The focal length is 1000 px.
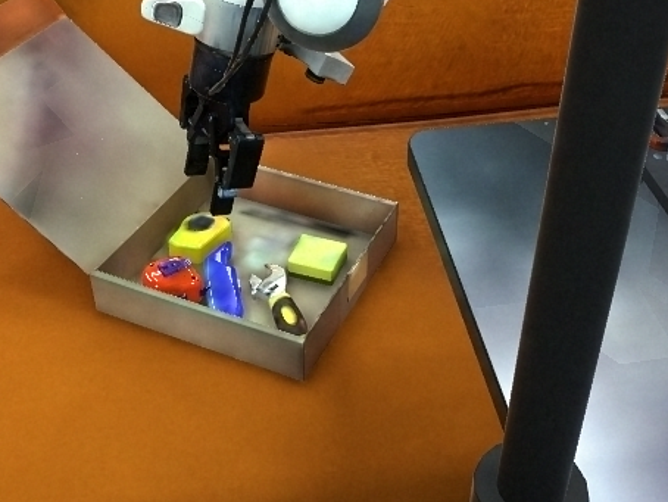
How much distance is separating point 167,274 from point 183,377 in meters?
0.11

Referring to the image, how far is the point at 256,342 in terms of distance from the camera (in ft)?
3.17

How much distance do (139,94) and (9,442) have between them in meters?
0.43

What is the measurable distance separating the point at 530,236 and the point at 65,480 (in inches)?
19.54

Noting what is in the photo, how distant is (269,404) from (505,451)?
1.599 feet

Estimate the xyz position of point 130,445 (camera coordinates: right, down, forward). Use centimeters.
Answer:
(-18.8, 17.7, 94.8)

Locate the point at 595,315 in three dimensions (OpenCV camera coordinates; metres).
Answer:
(0.111, 0.027, 0.427)

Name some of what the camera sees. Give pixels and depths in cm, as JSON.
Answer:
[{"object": "small yellow-green block", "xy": [333, 258], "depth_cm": 108.0}, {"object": "blue utility knife", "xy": [224, 276], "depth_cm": 106.1}, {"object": "adjustable wrench", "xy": [283, 315], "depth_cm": 101.5}]

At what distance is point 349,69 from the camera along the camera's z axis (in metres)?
0.94

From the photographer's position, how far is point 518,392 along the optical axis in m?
0.47

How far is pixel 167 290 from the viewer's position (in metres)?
1.03

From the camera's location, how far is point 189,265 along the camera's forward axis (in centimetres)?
104.8

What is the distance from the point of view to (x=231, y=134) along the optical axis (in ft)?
3.02

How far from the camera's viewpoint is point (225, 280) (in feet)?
3.46

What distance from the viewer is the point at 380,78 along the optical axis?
1.31 meters
